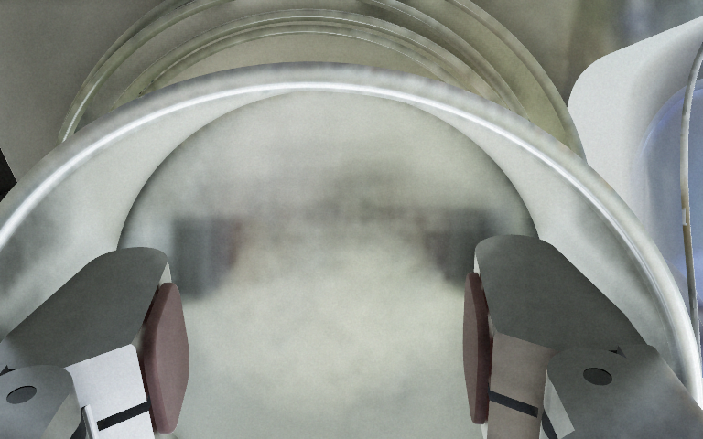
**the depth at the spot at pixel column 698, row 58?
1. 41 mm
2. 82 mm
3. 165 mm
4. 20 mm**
3

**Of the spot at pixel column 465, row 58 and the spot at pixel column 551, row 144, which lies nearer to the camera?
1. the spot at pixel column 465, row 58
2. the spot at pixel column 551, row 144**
2

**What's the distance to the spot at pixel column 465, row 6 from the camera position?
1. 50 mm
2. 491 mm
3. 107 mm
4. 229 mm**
4

